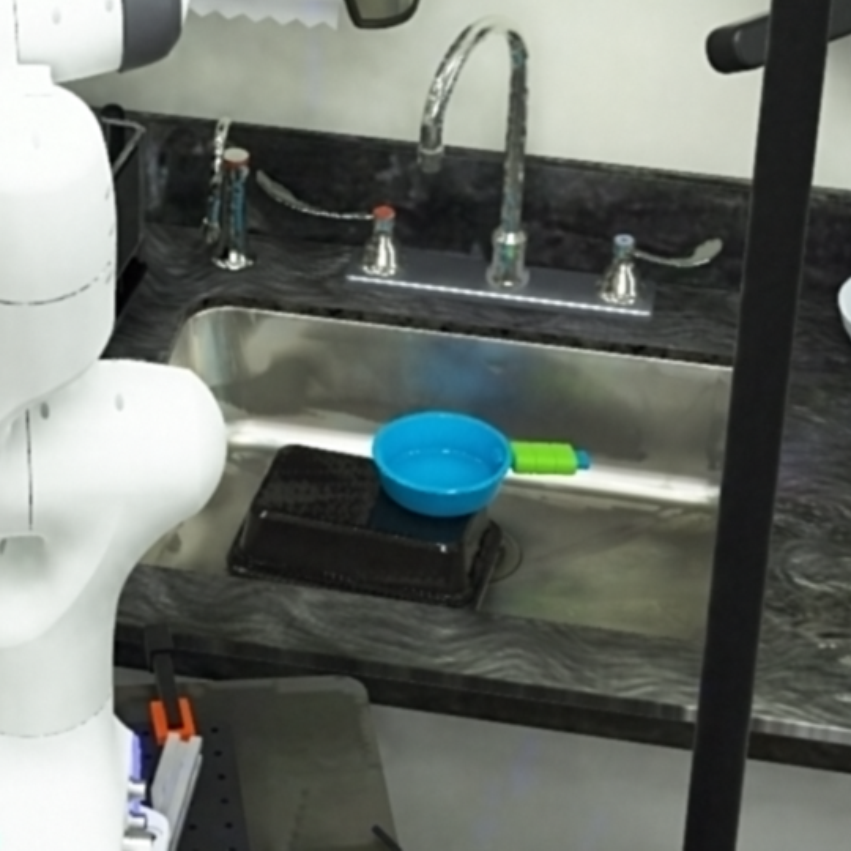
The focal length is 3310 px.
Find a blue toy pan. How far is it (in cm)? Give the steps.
Pixel: (416, 459)
Opposite edges: (375, 464), (589, 464)
Size in pixels = 589 - 375 = 214 px
Actual size ≈ 18.7 cm
Distance = focal length · actual size / size in pixels = 3310 · 18.7 / 214 = 289.2 cm
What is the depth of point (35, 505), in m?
2.086
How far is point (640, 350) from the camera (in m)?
2.881
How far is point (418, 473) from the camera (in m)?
2.848
